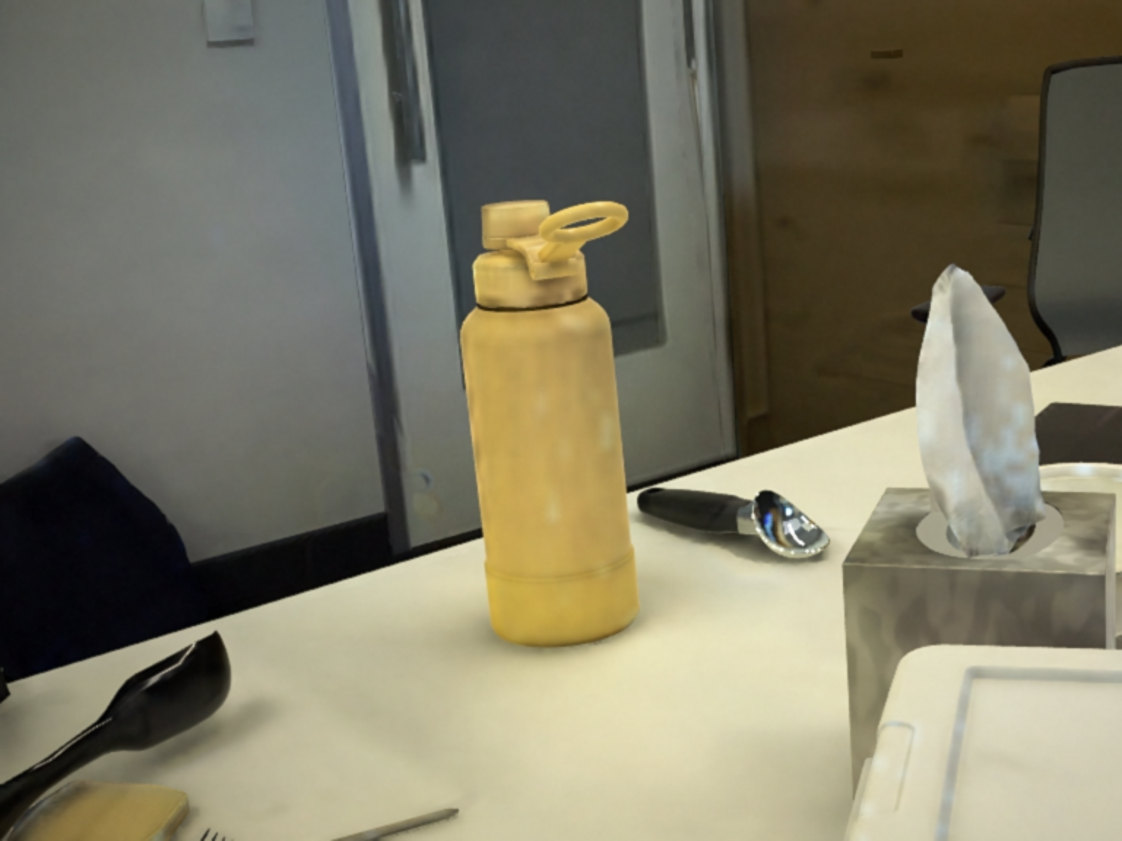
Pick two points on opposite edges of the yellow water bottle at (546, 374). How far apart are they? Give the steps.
Physical span ~ 26.6 cm
Edge pixels: (541, 200), (555, 646)
Span in pixels = sqrt((555 - 541)**2 + (646 - 200)**2) = 446 px
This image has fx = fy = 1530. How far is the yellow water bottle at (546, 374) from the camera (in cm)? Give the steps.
Depth = focal length * physical span / span in pixels = 1530 * 26.6 / 446 = 91.3 cm
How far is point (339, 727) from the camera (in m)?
0.831
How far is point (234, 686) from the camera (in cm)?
89.0
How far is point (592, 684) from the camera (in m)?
0.868
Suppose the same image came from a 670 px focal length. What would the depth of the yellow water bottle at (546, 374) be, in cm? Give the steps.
Depth = focal length * physical span / span in pixels = 670 * 26.6 / 446 = 40.0 cm
